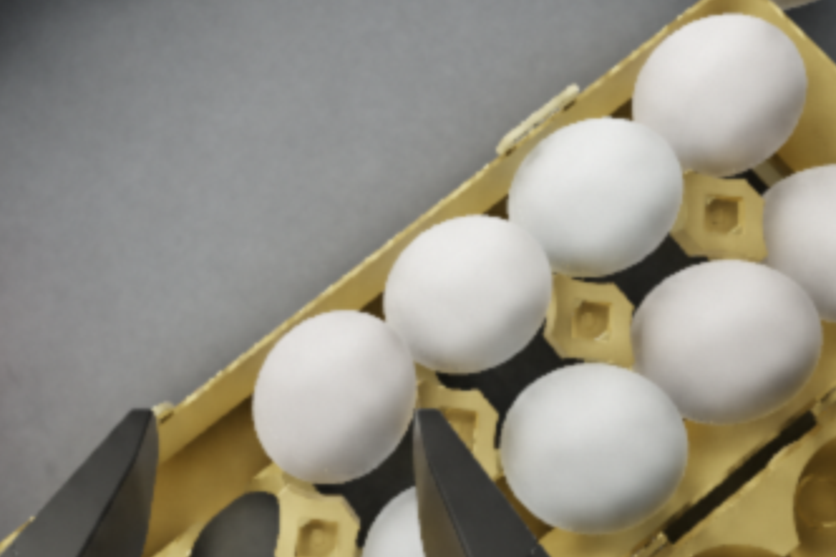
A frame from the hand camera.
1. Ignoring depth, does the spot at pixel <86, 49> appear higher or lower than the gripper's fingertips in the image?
Higher
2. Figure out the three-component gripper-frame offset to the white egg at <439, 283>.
Right by 1.3 inches, up by 0.0 inches, forward by 1.8 inches
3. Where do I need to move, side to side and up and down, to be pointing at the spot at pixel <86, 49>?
Left by 2.8 inches, up by 0.9 inches
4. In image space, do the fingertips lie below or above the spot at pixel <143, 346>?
Below
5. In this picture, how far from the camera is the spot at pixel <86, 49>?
Approximately 9.9 inches
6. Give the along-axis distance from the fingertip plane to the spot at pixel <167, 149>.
Approximately 4.7 inches
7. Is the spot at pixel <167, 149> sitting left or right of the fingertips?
Left
